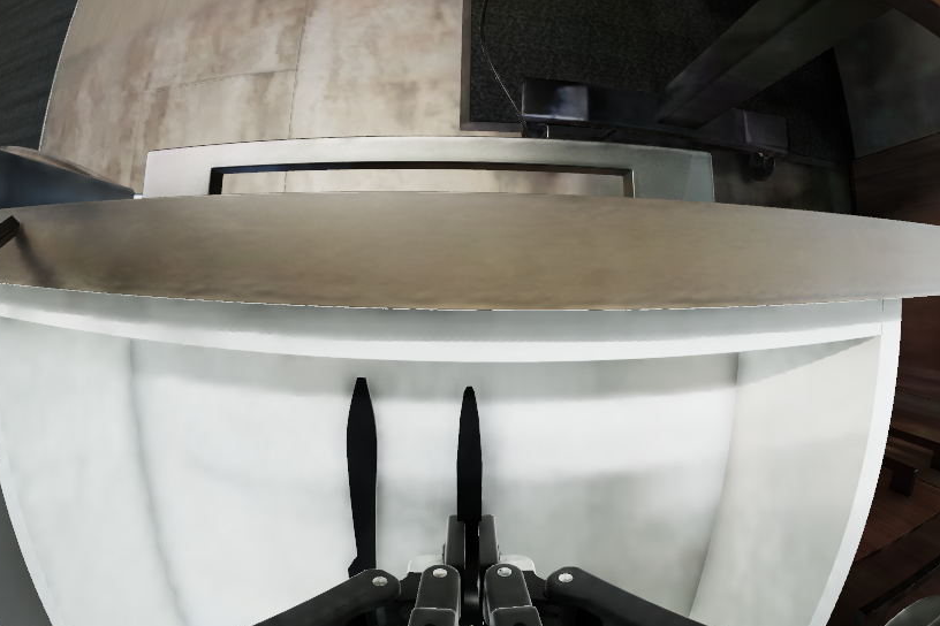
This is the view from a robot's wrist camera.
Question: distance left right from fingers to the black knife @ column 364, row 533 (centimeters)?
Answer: Probably 4.7 cm left.

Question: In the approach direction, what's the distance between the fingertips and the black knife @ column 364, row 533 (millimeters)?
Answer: Roughly 11 mm ahead of the tips.

